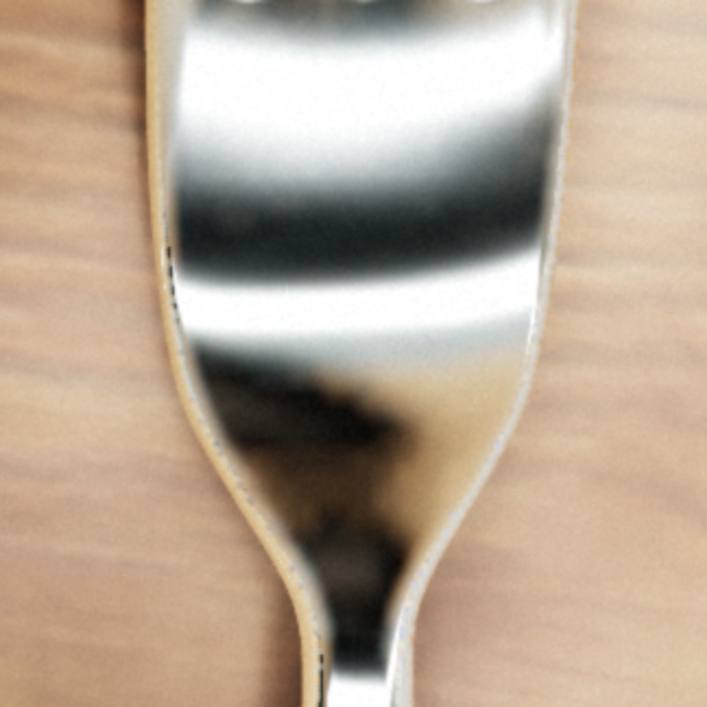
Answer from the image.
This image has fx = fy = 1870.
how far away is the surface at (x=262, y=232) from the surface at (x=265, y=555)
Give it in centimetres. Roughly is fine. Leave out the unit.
2

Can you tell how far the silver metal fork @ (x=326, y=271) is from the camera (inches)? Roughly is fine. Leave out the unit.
5

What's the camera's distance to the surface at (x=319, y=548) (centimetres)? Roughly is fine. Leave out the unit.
12

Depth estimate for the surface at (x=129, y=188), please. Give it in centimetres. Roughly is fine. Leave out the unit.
12

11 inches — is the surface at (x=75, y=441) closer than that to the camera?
yes

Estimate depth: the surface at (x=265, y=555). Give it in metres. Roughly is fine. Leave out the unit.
0.12

